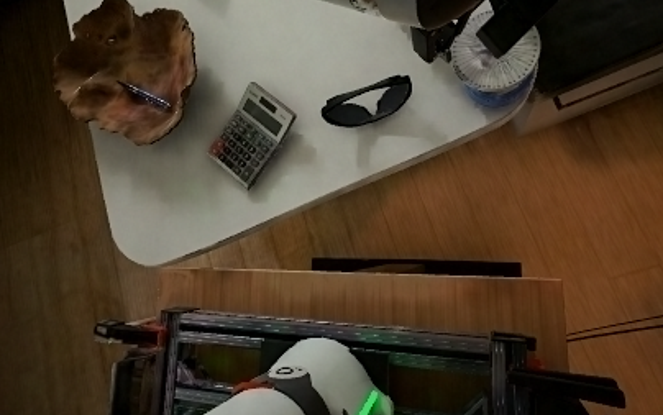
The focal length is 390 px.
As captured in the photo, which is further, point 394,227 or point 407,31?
point 394,227

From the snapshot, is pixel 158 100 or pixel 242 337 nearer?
pixel 242 337

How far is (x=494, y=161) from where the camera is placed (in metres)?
1.18

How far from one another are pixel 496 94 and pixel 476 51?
0.338 ft

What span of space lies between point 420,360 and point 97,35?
2.542 feet

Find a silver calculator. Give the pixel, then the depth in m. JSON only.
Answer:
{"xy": [242, 148], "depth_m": 0.642}

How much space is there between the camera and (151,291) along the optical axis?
160.9 centimetres

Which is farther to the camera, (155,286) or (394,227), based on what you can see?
(155,286)

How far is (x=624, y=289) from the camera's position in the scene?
1.04 m

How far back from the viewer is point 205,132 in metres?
0.69

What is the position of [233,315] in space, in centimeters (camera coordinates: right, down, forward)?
(-13.8, 15.4, 60.6)

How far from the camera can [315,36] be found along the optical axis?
63.1 centimetres

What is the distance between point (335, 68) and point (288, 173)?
0.18 metres

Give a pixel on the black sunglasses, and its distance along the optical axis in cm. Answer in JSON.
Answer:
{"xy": [360, 117], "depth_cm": 59.1}

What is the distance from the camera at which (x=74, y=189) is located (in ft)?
5.86

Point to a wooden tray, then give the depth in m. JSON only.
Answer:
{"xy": [146, 51], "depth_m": 0.724}

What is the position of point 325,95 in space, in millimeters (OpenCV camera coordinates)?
(-6, -180, 617)

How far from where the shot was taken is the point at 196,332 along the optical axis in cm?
60.1

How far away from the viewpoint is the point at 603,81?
2.734 feet

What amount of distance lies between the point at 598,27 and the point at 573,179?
545mm
